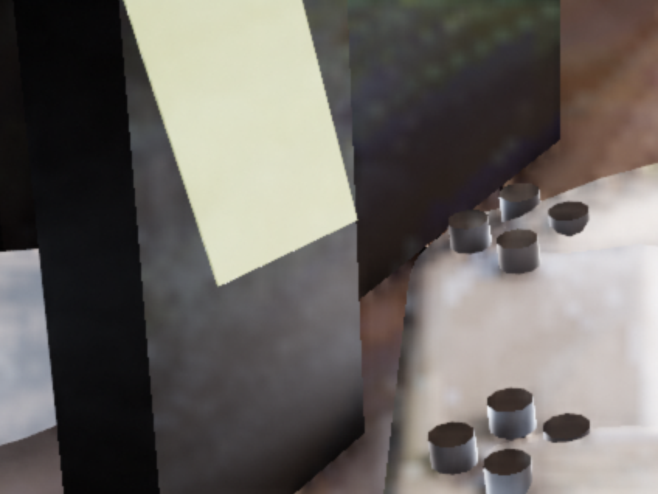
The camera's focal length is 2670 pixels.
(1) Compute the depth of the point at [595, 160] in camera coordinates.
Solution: 0.632 meters
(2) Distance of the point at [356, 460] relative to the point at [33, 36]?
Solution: 0.123 meters
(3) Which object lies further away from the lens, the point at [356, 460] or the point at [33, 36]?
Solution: The point at [356, 460]
